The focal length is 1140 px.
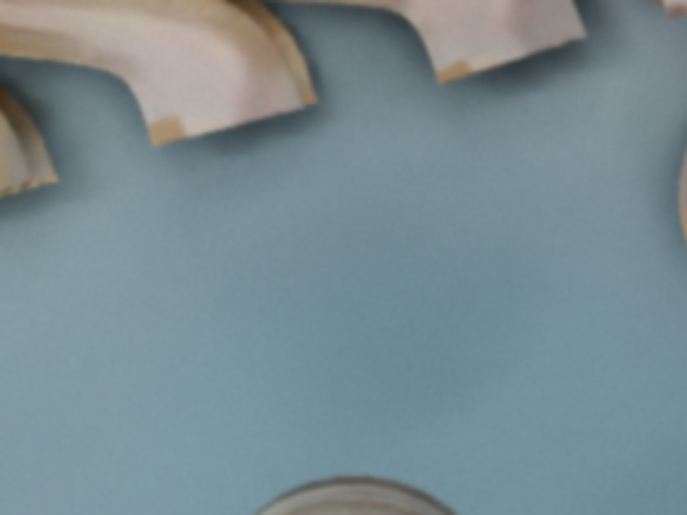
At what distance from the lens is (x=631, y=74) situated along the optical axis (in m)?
0.274

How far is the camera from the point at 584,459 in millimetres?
279

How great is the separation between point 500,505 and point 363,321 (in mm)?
58

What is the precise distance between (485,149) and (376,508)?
4.59 inches

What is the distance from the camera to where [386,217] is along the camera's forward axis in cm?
27.7

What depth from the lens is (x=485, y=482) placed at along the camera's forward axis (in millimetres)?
280

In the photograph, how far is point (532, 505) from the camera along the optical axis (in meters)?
0.280

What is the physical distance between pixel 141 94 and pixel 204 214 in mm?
32

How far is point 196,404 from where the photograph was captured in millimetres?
281

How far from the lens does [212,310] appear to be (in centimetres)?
28.0

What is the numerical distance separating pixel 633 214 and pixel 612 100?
28mm

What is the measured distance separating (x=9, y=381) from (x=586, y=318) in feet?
0.463

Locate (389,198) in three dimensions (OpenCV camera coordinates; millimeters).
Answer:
(11, -14, 277)

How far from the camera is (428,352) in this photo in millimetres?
279

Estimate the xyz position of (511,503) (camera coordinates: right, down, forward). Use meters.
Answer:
(0.042, 0.061, 0.280)

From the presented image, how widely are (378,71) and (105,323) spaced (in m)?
0.090

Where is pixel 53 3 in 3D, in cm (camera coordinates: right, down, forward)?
(-6.6, -5.8, 26.9)

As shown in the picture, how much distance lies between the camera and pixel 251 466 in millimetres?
282
